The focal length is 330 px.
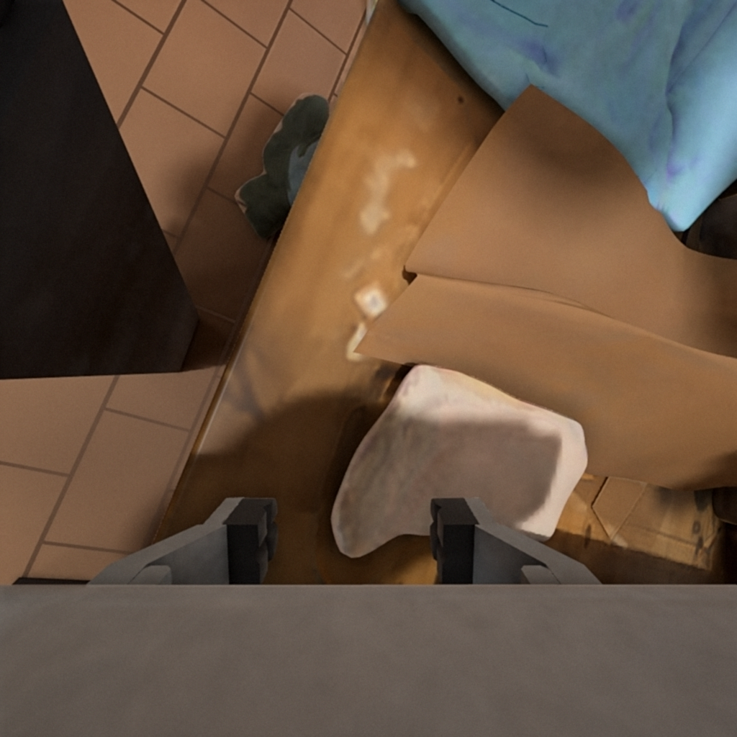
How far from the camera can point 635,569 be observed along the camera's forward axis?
24.7 cm

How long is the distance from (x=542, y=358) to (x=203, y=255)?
33.16 inches

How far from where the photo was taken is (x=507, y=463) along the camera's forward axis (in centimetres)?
15.8

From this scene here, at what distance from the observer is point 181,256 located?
0.771 meters

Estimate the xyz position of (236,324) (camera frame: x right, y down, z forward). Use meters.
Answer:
(-0.331, -0.109, 0.819)

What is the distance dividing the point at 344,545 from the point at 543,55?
27.5cm

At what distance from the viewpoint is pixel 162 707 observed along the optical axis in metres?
0.035

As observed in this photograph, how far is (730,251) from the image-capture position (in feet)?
1.029

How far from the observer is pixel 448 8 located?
164 mm

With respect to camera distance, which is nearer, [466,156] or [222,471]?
[222,471]

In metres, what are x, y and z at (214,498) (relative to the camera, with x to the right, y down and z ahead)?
(-0.062, 0.052, 0.130)

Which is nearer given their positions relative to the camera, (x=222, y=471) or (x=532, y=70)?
(x=222, y=471)

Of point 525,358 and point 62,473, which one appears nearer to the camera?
point 525,358

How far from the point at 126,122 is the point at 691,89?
98.3 centimetres

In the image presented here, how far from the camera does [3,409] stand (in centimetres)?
64.4

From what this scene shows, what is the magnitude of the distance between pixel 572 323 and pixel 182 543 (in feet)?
0.502

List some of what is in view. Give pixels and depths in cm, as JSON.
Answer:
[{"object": "folded cloth", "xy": [440, 418], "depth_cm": 13.5}]

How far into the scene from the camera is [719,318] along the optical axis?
0.699ft
